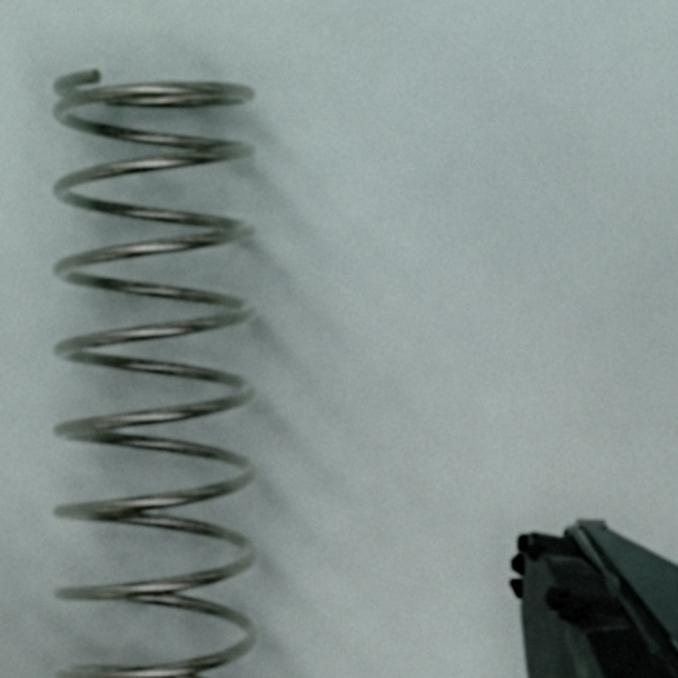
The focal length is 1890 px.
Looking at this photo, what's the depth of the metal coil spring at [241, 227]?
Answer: 141 millimeters
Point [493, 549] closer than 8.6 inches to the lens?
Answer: Yes
